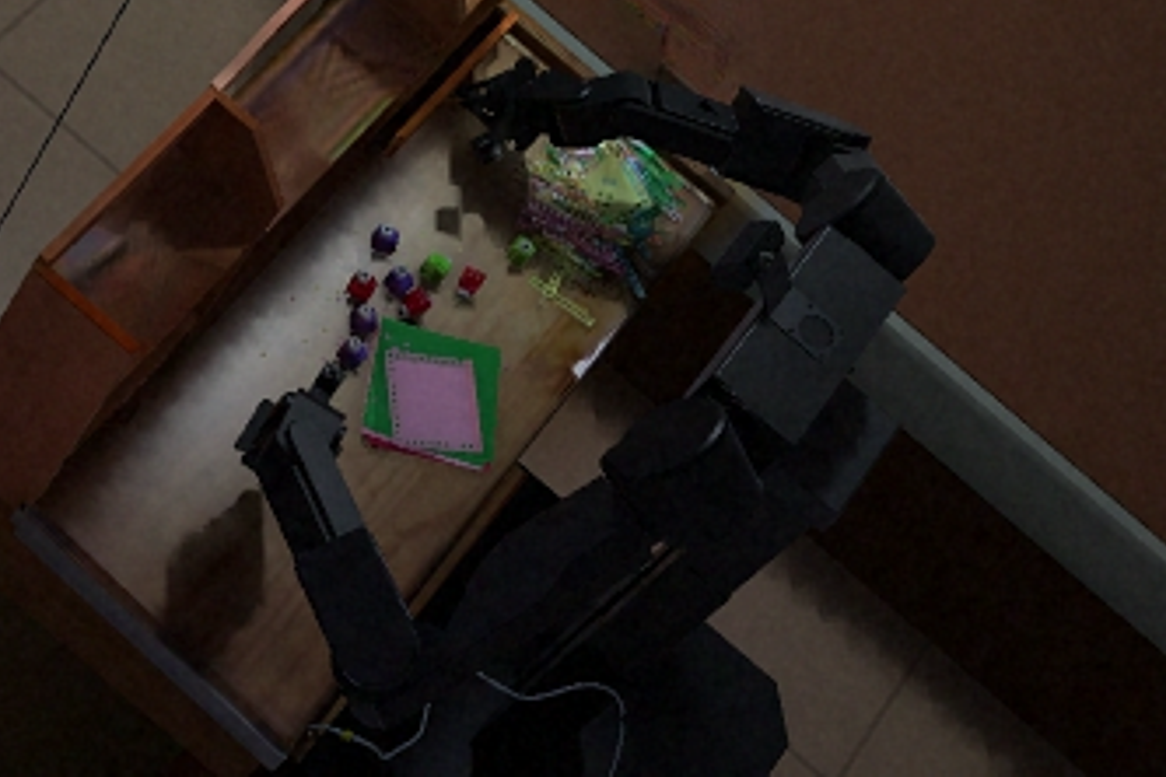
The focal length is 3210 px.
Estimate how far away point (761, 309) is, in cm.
335.0
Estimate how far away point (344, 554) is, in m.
3.21
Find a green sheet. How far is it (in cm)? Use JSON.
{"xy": [488, 393], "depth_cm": 374.7}
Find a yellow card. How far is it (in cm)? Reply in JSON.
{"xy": [607, 180], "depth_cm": 393.9}
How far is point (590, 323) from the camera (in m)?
3.86
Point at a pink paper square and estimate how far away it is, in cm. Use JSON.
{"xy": [428, 404], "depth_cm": 370.4}
